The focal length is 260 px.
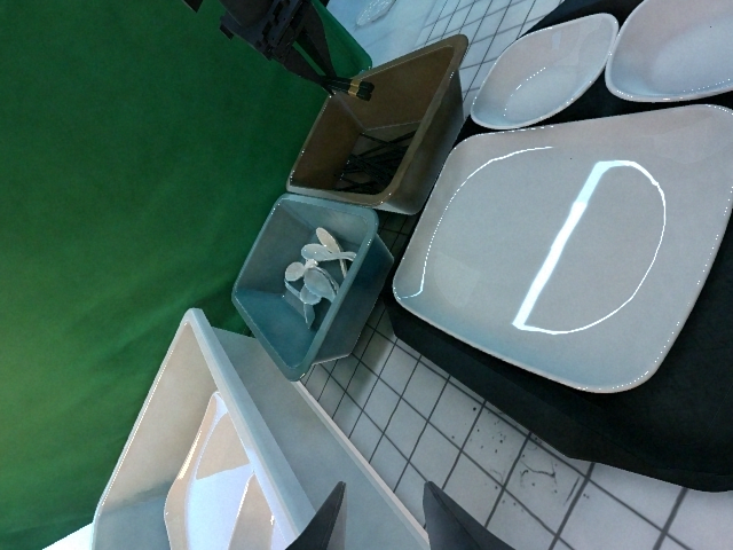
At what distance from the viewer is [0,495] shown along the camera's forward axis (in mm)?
418

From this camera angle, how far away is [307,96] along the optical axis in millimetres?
521

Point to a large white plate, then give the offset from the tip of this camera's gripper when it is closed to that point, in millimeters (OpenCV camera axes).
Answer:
[594, 248], offset (188, -99, 128)

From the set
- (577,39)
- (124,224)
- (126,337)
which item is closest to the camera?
(577,39)

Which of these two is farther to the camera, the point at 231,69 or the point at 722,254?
the point at 231,69

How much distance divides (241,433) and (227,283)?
0.370 m

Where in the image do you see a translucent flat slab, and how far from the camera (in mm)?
(372, 10), 701 mm

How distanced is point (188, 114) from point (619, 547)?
67.8 cm

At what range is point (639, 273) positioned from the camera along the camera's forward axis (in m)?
0.196

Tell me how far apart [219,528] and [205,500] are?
0.065 m

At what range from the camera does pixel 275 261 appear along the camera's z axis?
1.705ft

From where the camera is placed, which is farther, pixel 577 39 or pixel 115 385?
pixel 115 385

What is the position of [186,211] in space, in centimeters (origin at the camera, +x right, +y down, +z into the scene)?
(-31.9, -11.2, 45.4)

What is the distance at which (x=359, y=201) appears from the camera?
32.7 cm

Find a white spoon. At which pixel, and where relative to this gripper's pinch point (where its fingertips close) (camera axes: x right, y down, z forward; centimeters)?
[291,276], offset (-15.7, -7.3, 42.3)

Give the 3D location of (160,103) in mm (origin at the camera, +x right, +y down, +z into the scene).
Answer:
(-314, -261, 392)

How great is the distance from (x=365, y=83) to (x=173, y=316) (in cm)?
51.6

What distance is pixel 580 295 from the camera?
0.704 feet

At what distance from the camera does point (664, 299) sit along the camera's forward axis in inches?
7.03

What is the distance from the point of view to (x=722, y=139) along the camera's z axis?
7.05 inches
